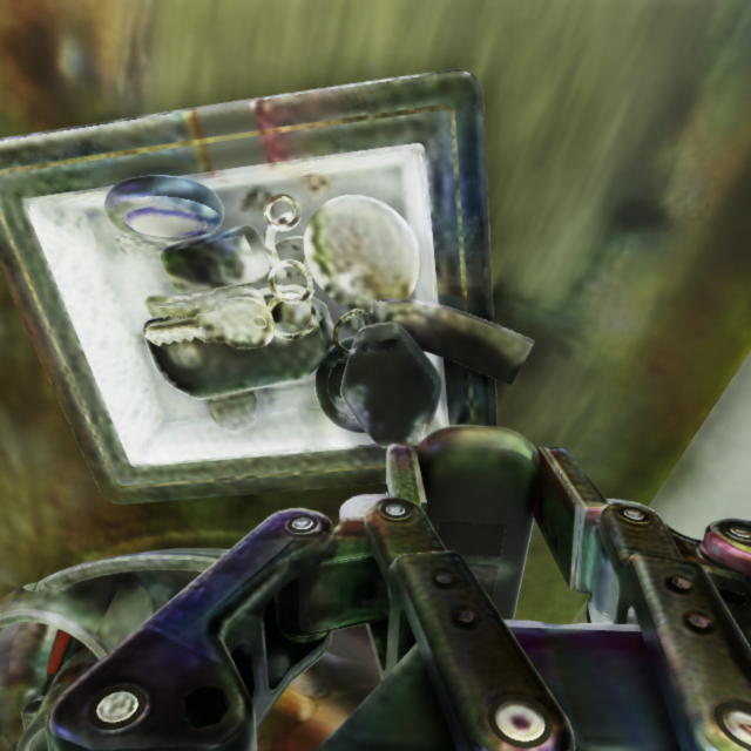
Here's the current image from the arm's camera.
How big is the sideways gap from the hand to the glossy oval ring near column 170, row 209, and which way, in meters? No need to be exact.
=> 0.09 m left
How much more must the gripper move forward for its fingers to be level with the glossy oval ring near column 170, row 209, in meters? No need to be exact.
=> 0.04 m
To line the tool tip up with the glossy oval ring near column 170, row 209, do you move up or down in the image?
=> Up
